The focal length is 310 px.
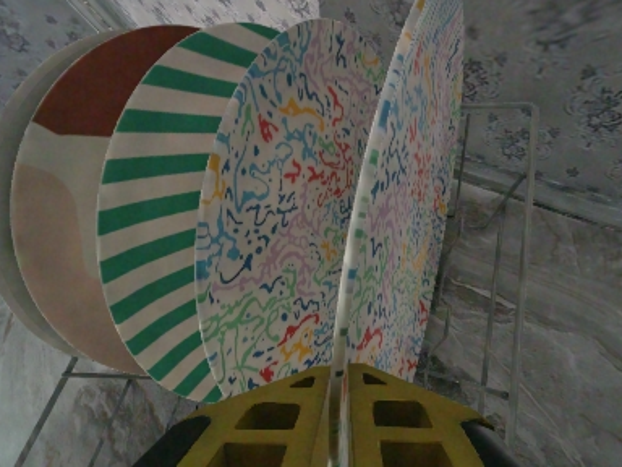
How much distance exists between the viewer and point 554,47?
205 millimetres

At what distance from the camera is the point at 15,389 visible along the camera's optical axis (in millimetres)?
446

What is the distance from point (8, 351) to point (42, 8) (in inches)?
19.43

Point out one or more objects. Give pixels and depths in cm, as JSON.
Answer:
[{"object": "grey wire dish rack", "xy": [511, 398], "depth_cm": 15.4}, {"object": "multicoloured patterned plate", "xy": [366, 305], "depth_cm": 11.4}]

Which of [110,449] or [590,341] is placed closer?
[590,341]

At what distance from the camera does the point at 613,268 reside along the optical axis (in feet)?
0.823

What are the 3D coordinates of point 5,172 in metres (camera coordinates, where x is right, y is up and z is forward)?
(-0.143, 0.029, 0.170)

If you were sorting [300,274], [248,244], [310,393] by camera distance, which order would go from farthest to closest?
[300,274] → [248,244] → [310,393]

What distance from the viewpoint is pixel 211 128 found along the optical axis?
0.179m

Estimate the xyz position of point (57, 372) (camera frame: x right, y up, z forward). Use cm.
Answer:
(-30.8, -17.1, 43.3)

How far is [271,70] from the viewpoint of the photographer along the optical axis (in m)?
0.136

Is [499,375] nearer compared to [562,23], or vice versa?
[562,23]

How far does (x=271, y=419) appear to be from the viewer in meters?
0.068

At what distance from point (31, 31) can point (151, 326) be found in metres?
0.601

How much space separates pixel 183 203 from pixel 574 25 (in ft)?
0.880

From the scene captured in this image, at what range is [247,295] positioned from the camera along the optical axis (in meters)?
0.150

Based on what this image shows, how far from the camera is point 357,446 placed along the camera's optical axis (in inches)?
1.95

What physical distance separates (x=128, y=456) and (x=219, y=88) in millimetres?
381
